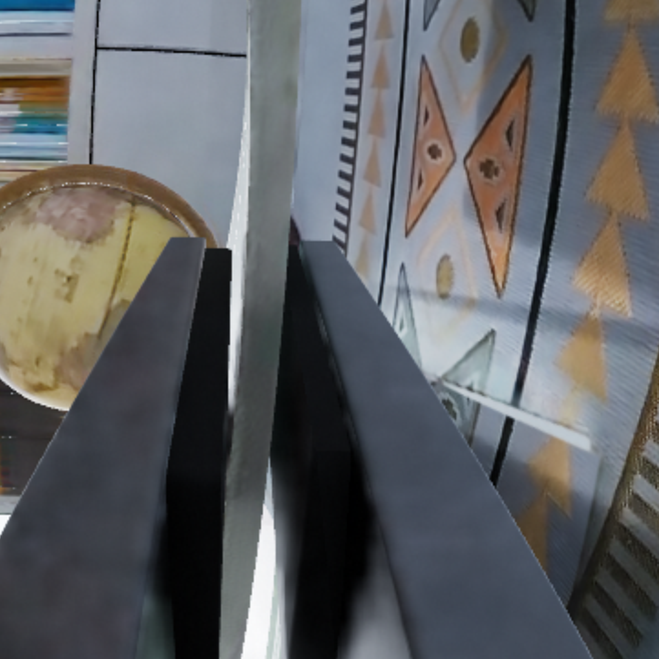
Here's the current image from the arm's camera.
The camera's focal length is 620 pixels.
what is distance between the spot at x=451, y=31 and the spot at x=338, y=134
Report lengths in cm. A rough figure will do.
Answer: 16 centimeters
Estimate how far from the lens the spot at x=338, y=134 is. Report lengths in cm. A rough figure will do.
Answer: 40 centimeters
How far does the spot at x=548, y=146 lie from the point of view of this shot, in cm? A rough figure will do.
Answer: 20 centimeters
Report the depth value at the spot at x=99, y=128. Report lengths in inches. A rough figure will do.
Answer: 21 inches
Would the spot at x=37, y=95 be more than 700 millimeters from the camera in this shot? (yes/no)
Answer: No
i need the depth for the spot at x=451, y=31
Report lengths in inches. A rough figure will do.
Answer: 10 inches
